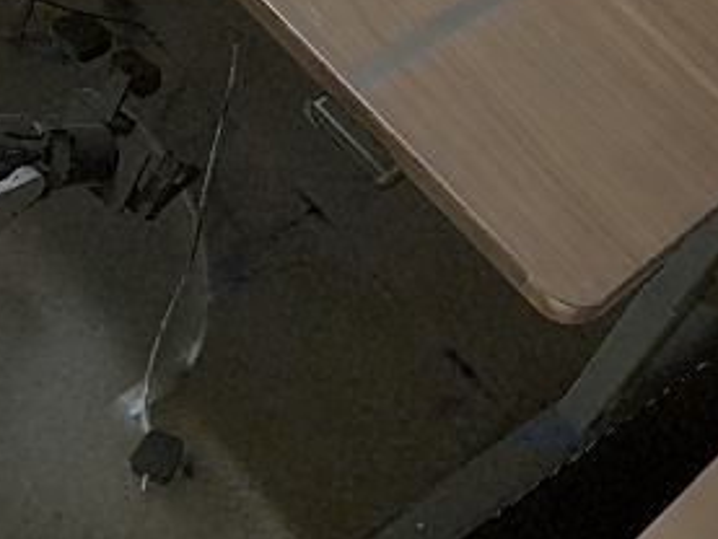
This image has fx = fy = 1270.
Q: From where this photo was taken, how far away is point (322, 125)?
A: 0.86 metres.
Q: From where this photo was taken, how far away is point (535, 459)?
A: 1.64 metres.
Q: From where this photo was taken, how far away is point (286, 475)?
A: 1.62 metres.
